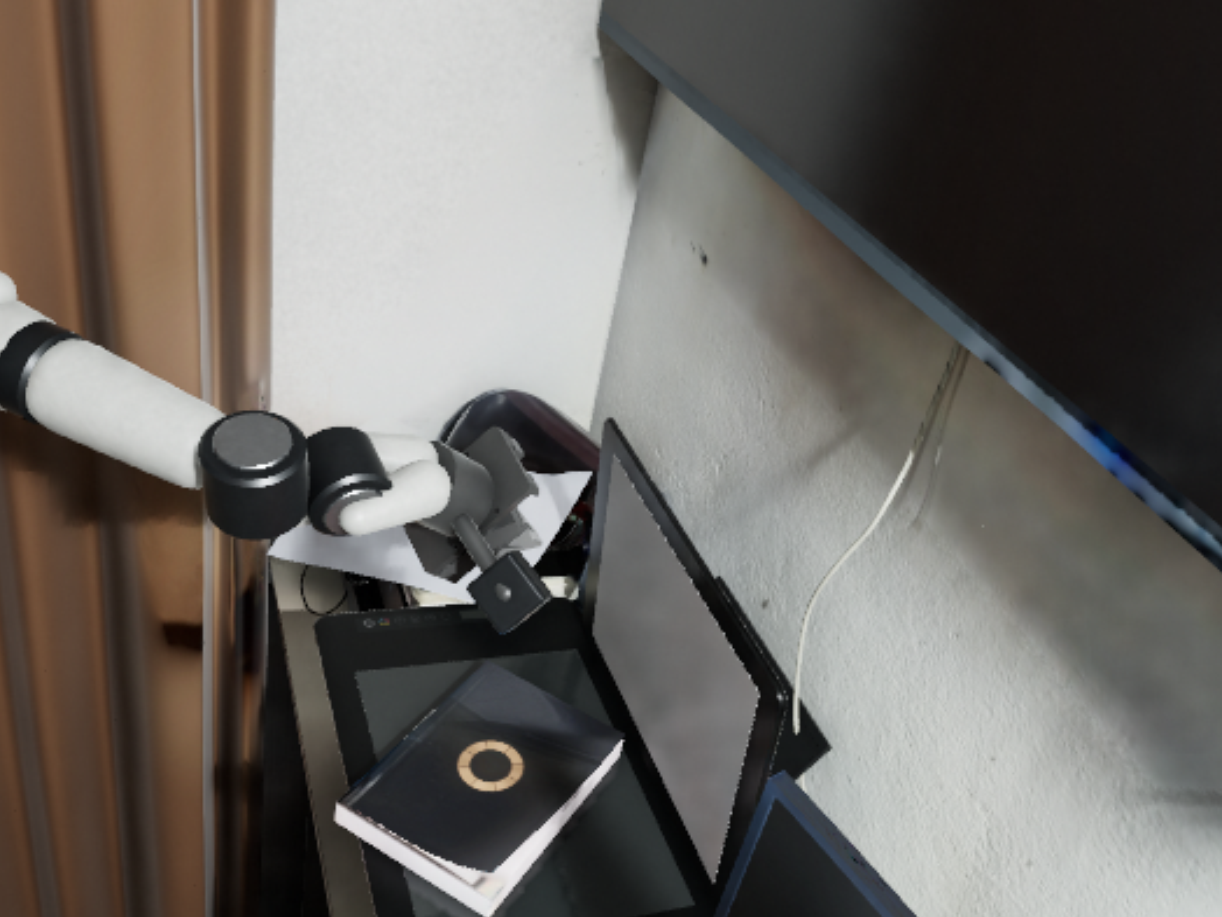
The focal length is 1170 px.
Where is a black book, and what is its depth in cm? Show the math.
Position in the image: (507, 808)
Opposite edges: (416, 725), (554, 837)
Apparent size = sqrt((554 - 416)**2 + (837 - 725)**2) = 178 px
Physical size ~ 15.6 cm
Depth = focal length * physical size / apparent size = 1170 * 15.6 / 178 = 102.5 cm
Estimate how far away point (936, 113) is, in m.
0.707
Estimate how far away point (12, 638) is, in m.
1.342
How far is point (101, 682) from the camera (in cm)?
147.7
